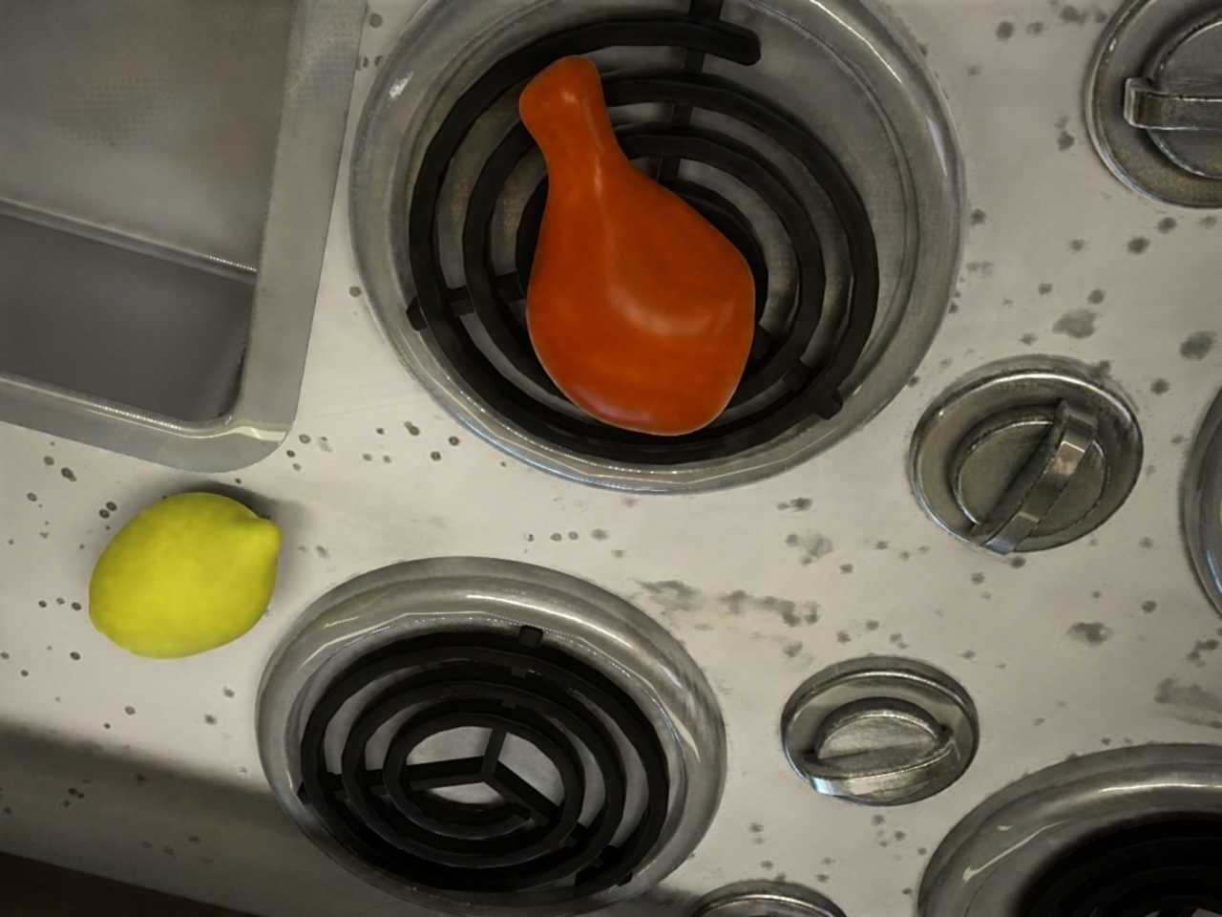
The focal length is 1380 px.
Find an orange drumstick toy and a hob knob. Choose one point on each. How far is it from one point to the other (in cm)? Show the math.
Orange drumstick toy: pixel (653, 284), depth ≈ 26.8 cm
Hob knob: pixel (1034, 495), depth ≈ 31.1 cm
Difference across the image ≈ 9.7 cm
Depth difference = 31.1 − 26.8 = 4.3 cm
Total distance = √(difference across the image² + depth difference²) = √(9.7² + 4.3²) = 10.6 cm
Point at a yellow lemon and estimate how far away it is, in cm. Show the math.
Pixel: (168, 607)
Opposite edges: (145, 658), (226, 496)
Span in pixels = √((226 − 145)² + (658 − 496)²) = 181 px
Actual span ≈ 4.4 cm
Distance = focal length × actual span ÷ span in pixels = 1380 × 4.4 ÷ 181 = 33.5 cm
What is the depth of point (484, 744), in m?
0.389
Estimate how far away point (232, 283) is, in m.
0.394
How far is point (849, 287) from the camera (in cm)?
30.3
